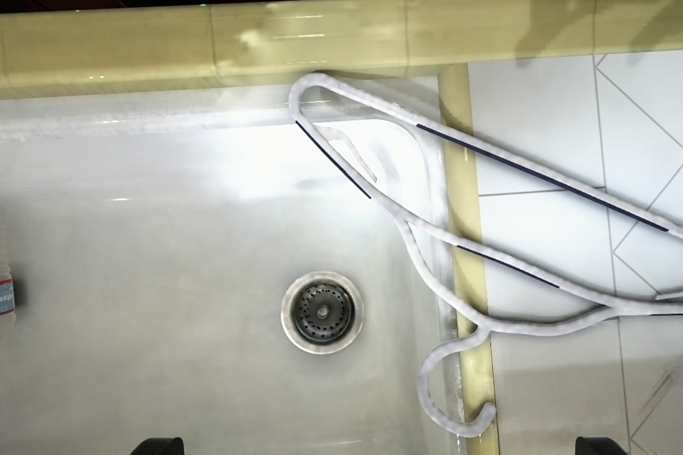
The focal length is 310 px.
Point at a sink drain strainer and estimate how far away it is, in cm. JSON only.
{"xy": [332, 316], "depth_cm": 44.7}
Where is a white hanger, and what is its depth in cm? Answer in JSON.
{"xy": [321, 141], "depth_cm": 24.5}
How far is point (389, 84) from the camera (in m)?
0.275
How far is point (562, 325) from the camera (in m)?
0.249
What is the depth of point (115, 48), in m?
0.243
